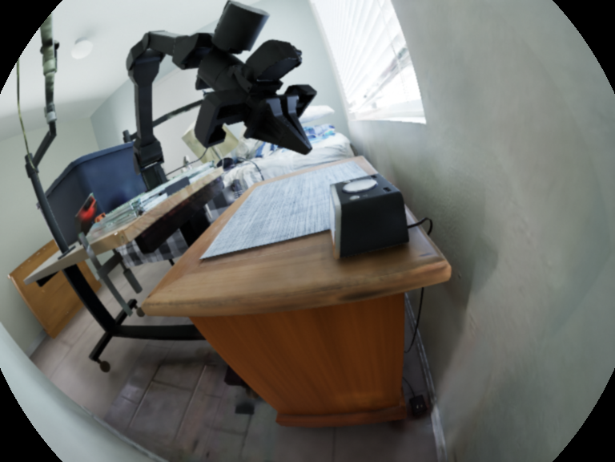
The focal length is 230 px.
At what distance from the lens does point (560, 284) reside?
0.099m

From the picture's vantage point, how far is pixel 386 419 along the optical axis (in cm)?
47.0

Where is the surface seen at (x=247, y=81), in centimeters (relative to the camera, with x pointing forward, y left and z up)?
(21.9, 6.9, 16.9)

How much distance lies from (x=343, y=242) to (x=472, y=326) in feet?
0.859

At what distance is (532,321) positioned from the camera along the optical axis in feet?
0.440

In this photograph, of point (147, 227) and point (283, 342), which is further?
point (147, 227)

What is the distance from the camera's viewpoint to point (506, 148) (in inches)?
5.85

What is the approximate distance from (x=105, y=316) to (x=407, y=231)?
65.63 inches

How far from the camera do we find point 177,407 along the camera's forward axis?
678 mm

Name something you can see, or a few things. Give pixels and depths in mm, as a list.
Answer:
- black alarm clock (352, 224): 228 mm
- grey placemat (304, 196): 509 mm
- alarm clock power cord (420, 403): 507 mm

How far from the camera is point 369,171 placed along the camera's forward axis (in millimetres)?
557

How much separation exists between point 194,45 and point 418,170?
46.8cm

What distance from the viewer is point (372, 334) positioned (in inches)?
12.56

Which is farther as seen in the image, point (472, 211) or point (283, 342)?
point (283, 342)

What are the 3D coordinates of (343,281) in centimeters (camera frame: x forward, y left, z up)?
(22.6, -3.6, -5.1)

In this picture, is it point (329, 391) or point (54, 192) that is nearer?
point (329, 391)

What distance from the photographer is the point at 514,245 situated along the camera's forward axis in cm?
16.6

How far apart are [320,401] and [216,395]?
547 mm
